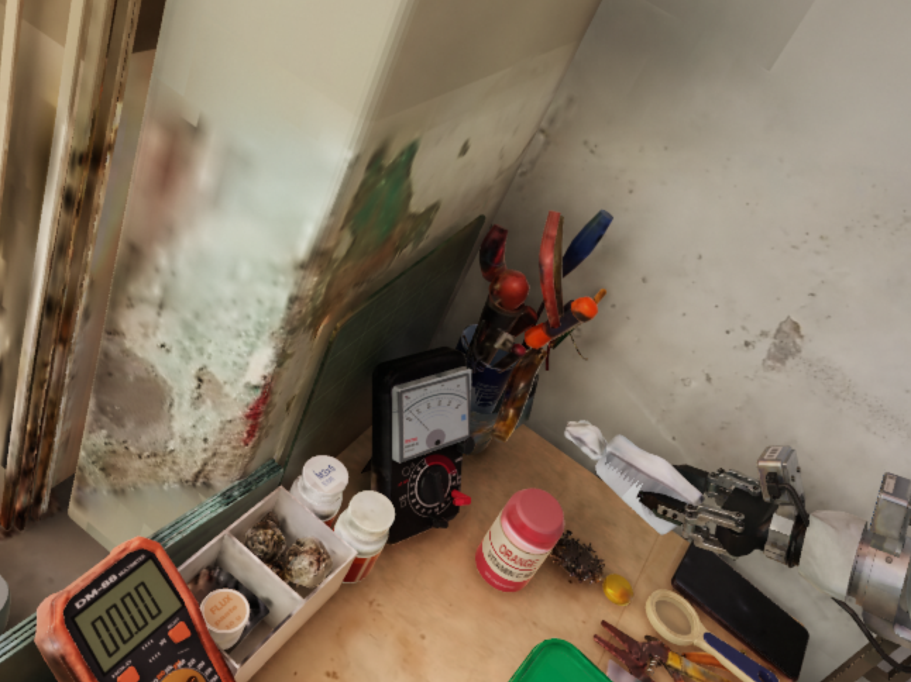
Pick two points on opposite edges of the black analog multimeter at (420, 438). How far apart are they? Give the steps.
Physical size ≈ 18.7 cm
Edges: (409, 538), (430, 349)
Apparent size = √((430 - 409)² + (538 - 349)²) = 190 px
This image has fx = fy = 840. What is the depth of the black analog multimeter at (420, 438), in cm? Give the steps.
Distance from the camera = focal length · physical size / apparent size = 840 · 18.7 / 190 = 82.7 cm
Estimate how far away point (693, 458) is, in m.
0.989
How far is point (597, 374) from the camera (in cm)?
100.6
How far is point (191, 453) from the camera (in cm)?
74.3
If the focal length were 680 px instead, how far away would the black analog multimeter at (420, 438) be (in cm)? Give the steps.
Distance from the camera = focal length · physical size / apparent size = 680 · 18.7 / 190 = 66.9 cm
